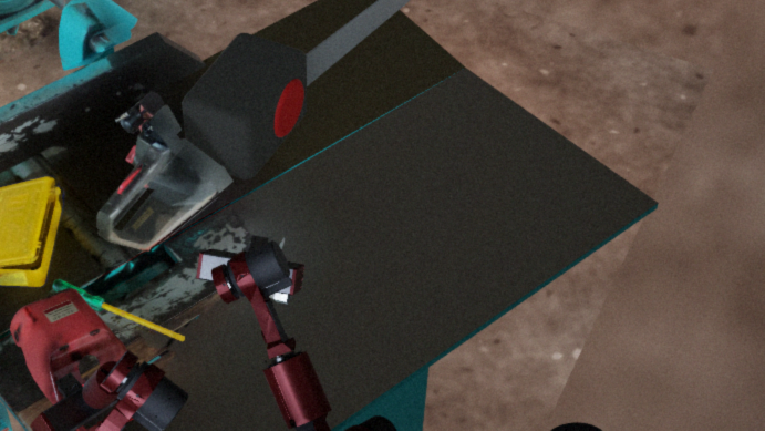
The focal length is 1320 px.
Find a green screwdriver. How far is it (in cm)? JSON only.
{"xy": [92, 301], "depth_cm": 220.3}
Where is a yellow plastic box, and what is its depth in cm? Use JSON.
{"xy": [20, 258], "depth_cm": 221.2}
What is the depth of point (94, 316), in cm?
205.7
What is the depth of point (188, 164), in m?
2.355
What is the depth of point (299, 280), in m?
2.126
